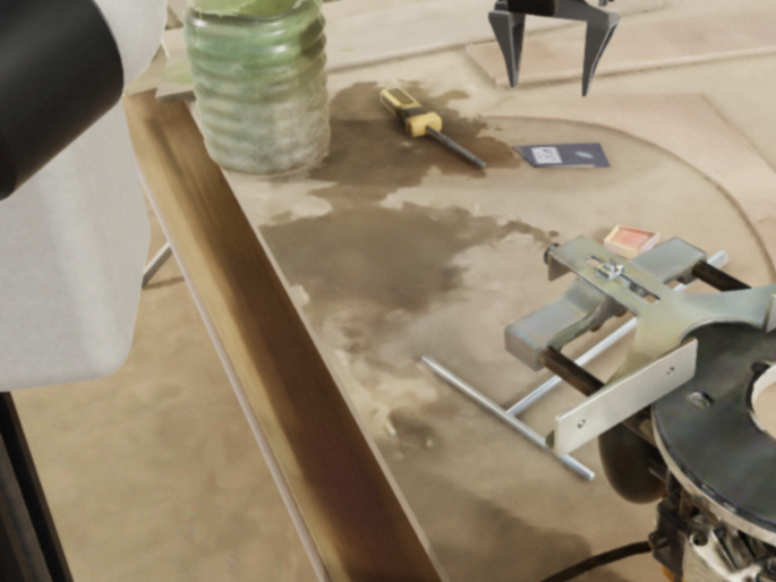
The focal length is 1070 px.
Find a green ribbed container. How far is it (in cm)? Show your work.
Location: (274, 34)
Endpoints: (190, 76), (326, 71)
Span in pixels = √((326 − 190)² + (76 − 71)²) = 136 px
Actual span ≈ 14.2 cm
Depth = focal length × actual span / span in pixels = 1070 × 14.2 / 136 = 111.7 cm
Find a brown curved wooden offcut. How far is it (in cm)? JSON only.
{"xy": [646, 117], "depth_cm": 128.9}
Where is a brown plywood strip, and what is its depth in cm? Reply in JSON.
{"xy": [724, 27], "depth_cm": 151.9}
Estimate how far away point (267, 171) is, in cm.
116.9
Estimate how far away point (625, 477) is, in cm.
60.4
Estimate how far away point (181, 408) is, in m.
2.000
